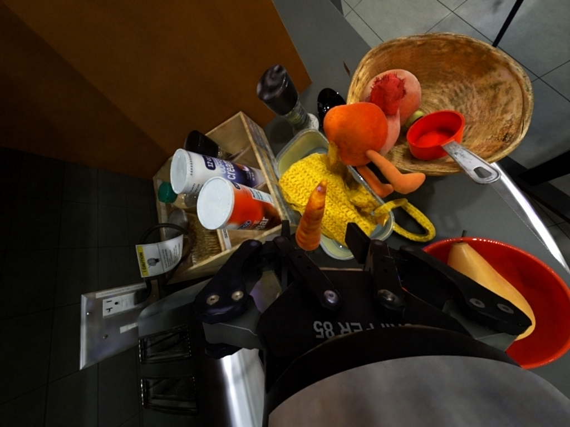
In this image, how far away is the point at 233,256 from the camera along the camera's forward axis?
102 millimetres

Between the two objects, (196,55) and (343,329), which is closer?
(343,329)

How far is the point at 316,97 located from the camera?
0.394m

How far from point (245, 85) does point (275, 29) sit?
10.4 centimetres

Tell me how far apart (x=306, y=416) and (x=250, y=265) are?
3.05 inches

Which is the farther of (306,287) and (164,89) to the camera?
(164,89)

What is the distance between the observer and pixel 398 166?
0.251 m

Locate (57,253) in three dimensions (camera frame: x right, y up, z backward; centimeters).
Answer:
(-39.5, -6.9, -29.8)

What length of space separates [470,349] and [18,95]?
53.2cm

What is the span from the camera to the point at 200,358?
0.652ft

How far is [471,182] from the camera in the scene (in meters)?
0.247

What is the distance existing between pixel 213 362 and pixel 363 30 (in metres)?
1.925

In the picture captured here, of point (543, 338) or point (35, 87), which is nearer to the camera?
point (543, 338)

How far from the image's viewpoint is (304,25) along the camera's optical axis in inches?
17.05

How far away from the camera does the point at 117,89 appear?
0.954ft

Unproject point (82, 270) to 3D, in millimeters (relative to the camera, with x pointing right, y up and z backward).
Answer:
(-368, -104, -311)

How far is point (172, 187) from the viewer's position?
1.038ft
